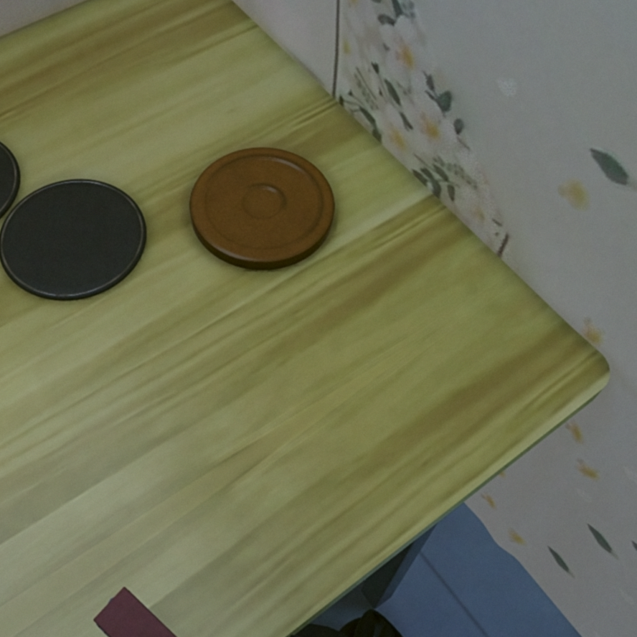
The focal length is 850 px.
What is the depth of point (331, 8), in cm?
64.5
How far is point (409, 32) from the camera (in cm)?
56.7
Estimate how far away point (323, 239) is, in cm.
63.6
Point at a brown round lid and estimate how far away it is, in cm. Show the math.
Location: (257, 221)
Endpoints: (189, 208), (334, 208)
Span in the image = 334 - 189 = 145 px
Physical span ~ 11.1 cm
Depth = focal length * physical span / span in the image = 850 * 11.1 / 145 = 65.1 cm
